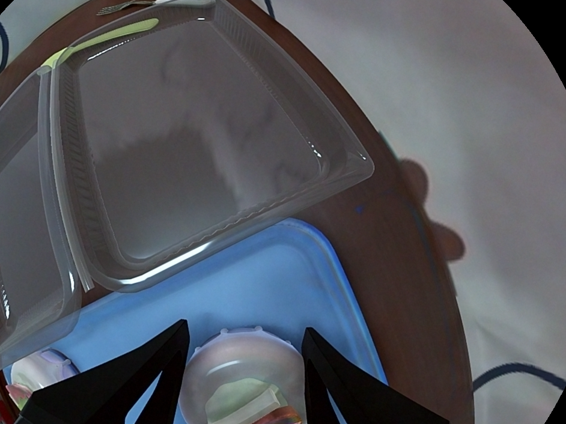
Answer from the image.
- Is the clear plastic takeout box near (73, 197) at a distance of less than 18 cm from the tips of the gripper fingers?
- Yes.
